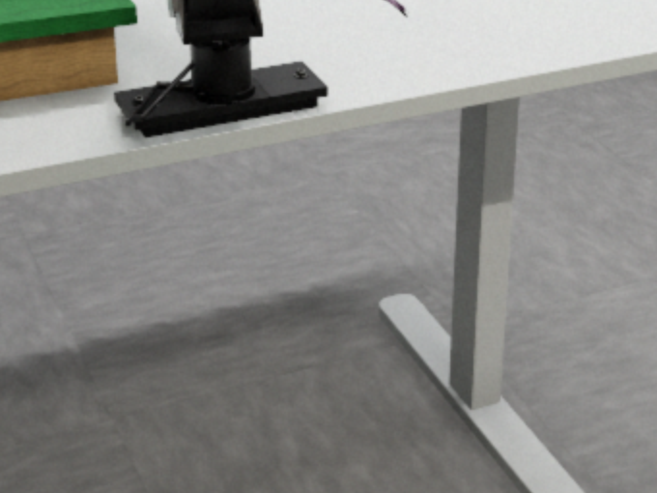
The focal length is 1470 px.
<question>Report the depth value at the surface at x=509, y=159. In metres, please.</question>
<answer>Depth: 2.12 meters.</answer>
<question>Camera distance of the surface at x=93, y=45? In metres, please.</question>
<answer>It's 1.58 meters away.</answer>
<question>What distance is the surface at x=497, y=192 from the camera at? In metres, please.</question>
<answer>That's 2.14 meters.</answer>
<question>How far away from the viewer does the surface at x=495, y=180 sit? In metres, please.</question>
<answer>Estimated at 2.13 meters.</answer>
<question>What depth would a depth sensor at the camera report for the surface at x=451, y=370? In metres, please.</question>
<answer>About 2.37 meters from the camera.</answer>
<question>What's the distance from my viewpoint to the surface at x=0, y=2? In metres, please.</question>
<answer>1.56 meters, roughly.</answer>
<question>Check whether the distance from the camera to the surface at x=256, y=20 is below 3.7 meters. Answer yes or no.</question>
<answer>Yes.</answer>
